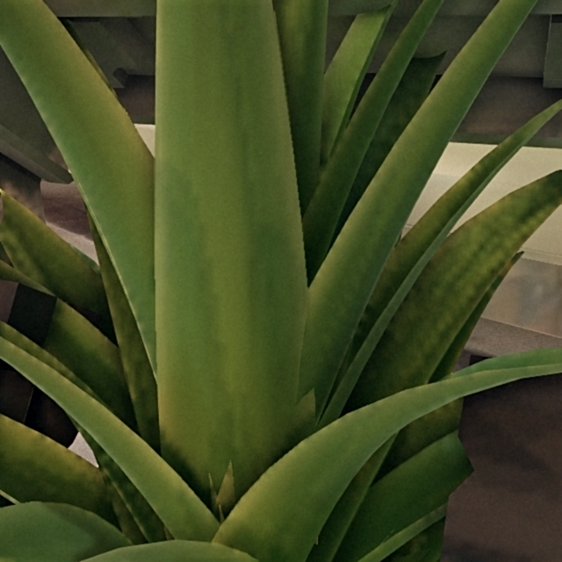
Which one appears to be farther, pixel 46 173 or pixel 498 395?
pixel 46 173

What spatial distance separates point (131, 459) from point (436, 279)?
0.137 feet

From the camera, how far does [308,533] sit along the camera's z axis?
6.4 cm

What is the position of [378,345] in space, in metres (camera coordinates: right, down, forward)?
(0.012, 0.008, 0.081)

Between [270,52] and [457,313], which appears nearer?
[270,52]

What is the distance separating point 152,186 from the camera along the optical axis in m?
0.046

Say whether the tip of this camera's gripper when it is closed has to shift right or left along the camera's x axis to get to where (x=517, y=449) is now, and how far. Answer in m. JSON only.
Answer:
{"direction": "right", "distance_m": 0.017}

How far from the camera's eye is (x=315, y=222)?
0.184 feet

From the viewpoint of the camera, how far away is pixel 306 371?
0.058m

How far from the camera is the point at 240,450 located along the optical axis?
60mm

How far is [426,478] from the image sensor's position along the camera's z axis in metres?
0.069

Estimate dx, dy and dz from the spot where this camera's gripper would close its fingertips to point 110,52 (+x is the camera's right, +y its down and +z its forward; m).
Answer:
(-0.023, -0.076, 0.002)

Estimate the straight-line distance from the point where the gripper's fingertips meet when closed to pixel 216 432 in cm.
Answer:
4.2

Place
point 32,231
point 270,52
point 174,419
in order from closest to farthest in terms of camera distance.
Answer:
point 270,52
point 174,419
point 32,231

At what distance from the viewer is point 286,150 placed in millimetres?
42

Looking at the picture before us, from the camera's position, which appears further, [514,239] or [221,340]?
[514,239]

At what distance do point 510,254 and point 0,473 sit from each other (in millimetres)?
58

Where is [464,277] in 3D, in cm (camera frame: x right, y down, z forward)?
(2.1, 0.0, 7.9)

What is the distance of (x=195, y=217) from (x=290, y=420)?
2.4 cm

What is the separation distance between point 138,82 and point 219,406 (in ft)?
0.186

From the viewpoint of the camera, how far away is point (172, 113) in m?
0.040

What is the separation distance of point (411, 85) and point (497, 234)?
0.020 metres

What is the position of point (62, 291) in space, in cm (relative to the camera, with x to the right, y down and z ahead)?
(-2.6, 0.1, 8.2)

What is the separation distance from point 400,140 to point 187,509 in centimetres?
3.8

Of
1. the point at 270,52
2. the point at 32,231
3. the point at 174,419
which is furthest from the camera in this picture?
the point at 32,231

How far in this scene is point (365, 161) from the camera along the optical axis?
77 millimetres
